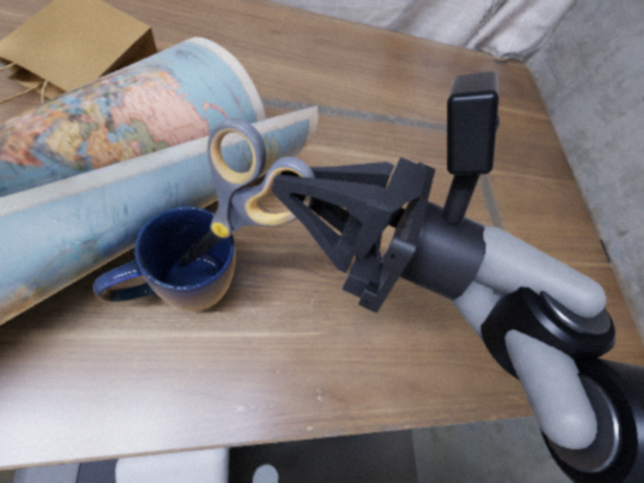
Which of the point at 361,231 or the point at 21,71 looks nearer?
the point at 361,231

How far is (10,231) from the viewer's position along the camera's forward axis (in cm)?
26.0

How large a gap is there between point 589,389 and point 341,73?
61.0 cm

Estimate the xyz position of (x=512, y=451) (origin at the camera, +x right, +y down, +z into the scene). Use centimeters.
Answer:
(43.5, 47.6, 76.8)

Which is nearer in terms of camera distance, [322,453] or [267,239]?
[267,239]

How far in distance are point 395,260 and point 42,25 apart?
1.802ft

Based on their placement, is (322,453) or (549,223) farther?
(322,453)

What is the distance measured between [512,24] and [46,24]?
81.9cm

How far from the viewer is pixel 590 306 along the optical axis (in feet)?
0.585

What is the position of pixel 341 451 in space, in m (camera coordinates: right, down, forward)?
(0.067, 0.692, 1.149)

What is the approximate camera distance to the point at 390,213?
0.203 meters

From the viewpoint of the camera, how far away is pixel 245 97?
0.406 metres

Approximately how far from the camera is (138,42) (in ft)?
1.601

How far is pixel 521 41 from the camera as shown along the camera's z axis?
749mm

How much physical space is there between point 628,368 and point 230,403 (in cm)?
33.9

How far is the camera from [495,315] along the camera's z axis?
0.704 feet

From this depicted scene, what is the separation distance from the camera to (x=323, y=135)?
0.559 m

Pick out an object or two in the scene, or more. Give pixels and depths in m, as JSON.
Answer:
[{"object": "scissors", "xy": [235, 215], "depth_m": 0.294}]
